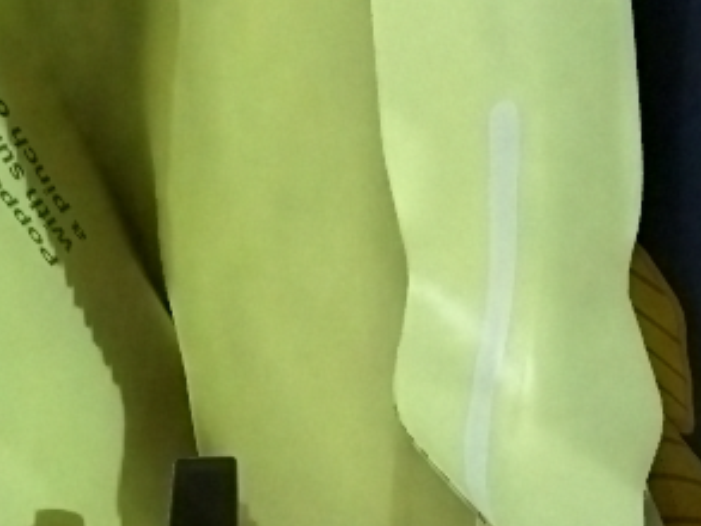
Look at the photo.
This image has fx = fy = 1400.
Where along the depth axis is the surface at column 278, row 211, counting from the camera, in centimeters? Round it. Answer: Estimated at 20 centimeters.
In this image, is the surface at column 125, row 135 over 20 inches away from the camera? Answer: nope
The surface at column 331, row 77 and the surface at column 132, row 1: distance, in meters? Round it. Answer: Straight line: 0.08 meters.
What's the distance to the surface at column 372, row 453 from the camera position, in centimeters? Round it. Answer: 19 centimeters or so.
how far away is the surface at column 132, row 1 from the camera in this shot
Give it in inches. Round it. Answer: About 10 inches.
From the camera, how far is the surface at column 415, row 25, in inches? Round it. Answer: Depth: 6 inches.
